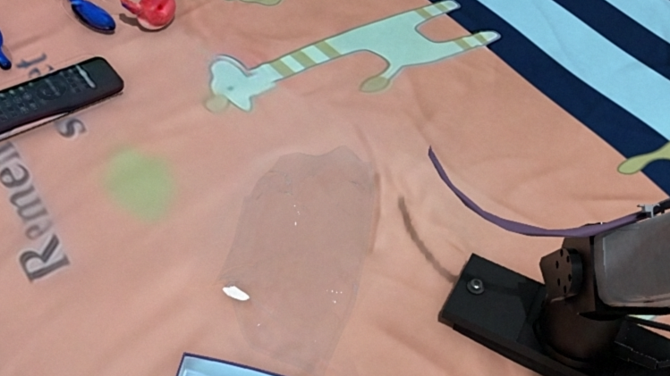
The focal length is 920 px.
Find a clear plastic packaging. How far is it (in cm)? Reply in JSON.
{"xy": [322, 255], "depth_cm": 82.3}
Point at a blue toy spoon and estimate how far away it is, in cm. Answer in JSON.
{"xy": [89, 16], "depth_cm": 108.3}
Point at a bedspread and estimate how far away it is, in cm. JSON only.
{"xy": [241, 80], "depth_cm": 104.0}
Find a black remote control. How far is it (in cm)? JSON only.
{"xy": [84, 80], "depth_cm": 100.1}
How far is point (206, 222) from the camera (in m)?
0.875
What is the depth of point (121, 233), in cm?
86.6
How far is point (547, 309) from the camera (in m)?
0.750
